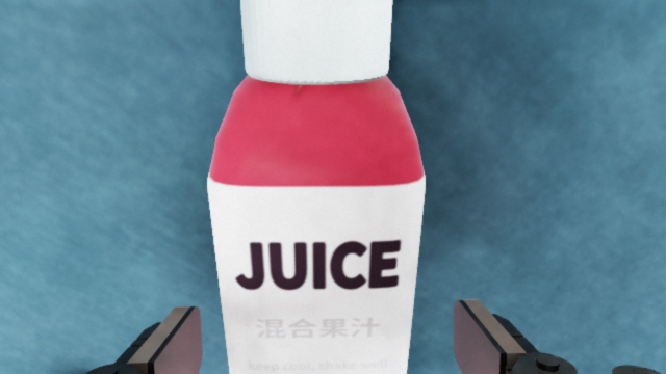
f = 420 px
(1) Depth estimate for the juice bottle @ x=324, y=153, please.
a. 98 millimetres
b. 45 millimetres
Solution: a
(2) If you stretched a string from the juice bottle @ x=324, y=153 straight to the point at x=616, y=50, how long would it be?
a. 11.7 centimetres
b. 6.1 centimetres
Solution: a
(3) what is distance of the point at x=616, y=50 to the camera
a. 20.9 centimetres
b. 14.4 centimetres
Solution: b
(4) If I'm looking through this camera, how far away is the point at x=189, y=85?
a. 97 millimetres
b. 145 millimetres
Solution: b
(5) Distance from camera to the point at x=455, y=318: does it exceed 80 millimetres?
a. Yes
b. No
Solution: a
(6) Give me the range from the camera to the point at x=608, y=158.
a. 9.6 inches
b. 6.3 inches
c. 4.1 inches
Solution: b
